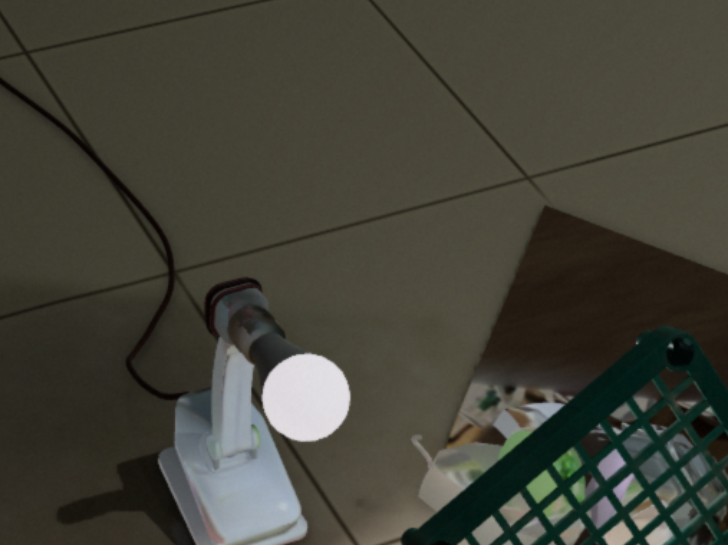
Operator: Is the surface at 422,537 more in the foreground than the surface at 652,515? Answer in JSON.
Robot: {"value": true}
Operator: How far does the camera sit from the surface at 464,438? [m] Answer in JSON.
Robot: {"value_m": 2.10}
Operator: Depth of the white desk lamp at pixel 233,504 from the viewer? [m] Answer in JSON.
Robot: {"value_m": 1.97}
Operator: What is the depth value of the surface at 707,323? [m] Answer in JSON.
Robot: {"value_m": 2.25}
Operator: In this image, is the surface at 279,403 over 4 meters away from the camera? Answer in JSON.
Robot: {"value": false}
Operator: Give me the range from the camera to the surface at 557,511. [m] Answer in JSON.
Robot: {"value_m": 1.94}
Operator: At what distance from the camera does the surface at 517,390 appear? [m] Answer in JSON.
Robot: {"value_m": 2.15}
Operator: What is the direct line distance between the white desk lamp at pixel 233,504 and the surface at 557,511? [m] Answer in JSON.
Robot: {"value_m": 0.28}
